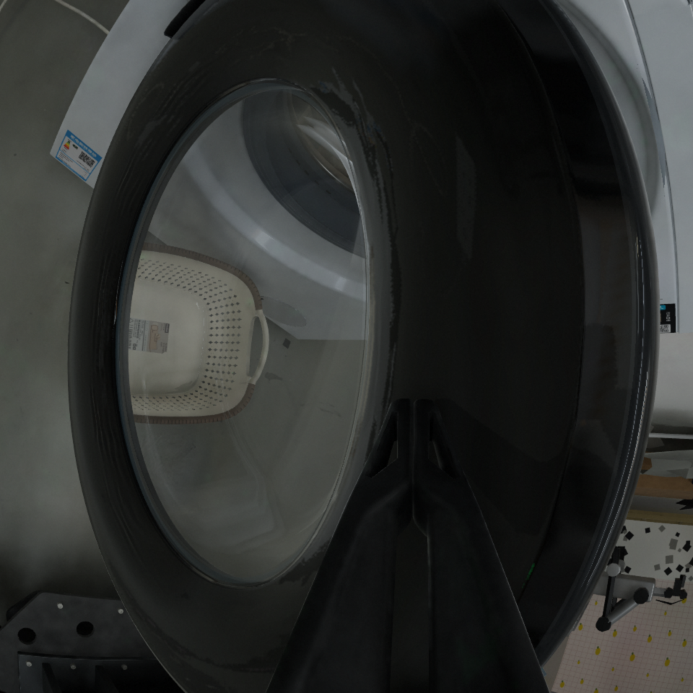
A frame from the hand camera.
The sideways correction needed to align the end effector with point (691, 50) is 17.3 centimetres right.
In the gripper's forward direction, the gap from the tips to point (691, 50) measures 18.3 centimetres.
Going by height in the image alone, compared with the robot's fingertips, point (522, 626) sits lower.
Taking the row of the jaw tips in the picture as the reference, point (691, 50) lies above it.
